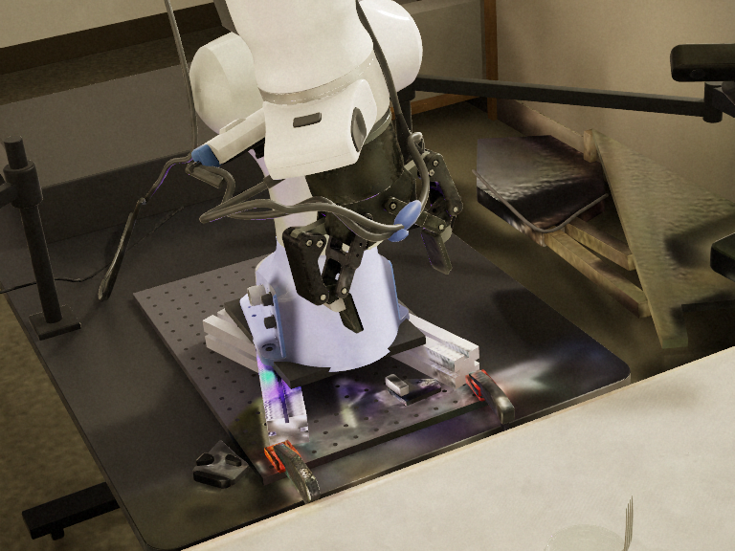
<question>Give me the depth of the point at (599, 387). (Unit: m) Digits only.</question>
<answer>1.47</answer>
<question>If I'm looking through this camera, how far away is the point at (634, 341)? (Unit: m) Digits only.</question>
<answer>2.89</answer>
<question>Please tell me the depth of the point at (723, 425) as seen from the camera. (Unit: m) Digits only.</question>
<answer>1.36</answer>
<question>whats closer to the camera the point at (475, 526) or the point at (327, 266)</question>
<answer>point at (327, 266)</answer>
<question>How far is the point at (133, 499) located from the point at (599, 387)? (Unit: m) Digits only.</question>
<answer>0.54</answer>
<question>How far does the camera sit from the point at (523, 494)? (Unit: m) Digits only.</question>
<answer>1.28</answer>
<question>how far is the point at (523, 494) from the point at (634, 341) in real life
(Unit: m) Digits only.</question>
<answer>1.67</answer>
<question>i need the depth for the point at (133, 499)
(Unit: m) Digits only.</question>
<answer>1.35</answer>
